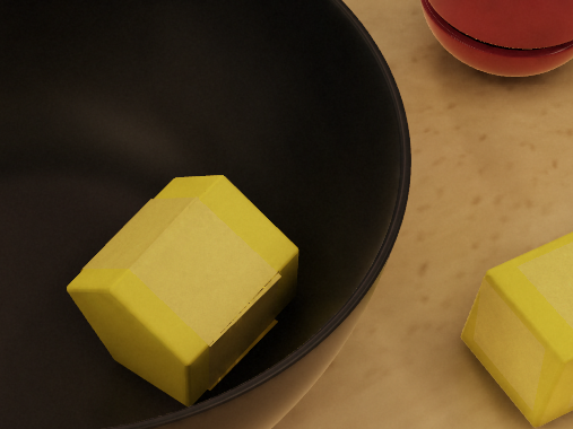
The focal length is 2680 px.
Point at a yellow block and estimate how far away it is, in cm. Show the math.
Pixel: (202, 294)
Endpoints: (125, 224), (251, 348)
Size in pixels = √((251 - 125)² + (348 - 224)²) = 177 px
True size ≈ 4.2 cm
Distance = focal length · true size / size in pixels = 2680 · 4.2 / 177 = 63.6 cm
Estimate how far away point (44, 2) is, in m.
0.67
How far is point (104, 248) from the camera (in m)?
0.63
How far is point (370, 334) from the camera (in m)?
0.66
